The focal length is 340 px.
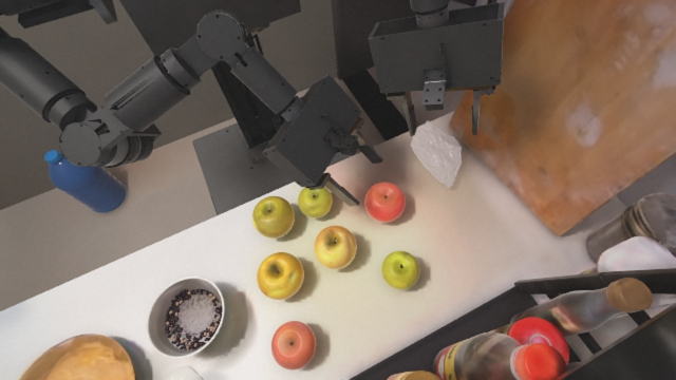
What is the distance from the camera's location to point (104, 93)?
1442 millimetres

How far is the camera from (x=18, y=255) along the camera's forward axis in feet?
5.057

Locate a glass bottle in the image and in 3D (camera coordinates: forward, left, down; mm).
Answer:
[594, 308], at (366, -273, 127)

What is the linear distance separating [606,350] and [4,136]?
77.29 inches

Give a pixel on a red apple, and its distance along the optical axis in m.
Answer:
[390,202], 0.622 m

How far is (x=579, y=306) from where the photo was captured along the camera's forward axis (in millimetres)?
383

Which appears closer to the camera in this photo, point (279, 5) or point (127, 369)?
point (127, 369)

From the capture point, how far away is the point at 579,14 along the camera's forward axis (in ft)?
1.562

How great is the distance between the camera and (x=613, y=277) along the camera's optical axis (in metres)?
0.387

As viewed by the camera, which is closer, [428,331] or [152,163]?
[428,331]

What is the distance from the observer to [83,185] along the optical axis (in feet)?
4.690

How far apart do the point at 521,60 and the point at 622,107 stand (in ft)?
0.544

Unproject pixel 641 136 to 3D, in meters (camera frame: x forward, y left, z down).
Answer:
(0.464, -0.411, -0.072)

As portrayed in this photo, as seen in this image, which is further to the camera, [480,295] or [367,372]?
[480,295]

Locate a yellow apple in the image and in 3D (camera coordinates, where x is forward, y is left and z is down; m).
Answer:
[340, 243], at (0.586, -0.005, 0.091)

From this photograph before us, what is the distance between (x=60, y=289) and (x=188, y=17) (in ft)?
1.818

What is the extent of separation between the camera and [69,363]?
0.560 metres

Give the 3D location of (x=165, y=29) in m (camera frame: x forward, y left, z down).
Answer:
(0.588, 0.296, -0.276)

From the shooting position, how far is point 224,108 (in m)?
1.783

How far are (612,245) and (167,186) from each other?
170.0cm
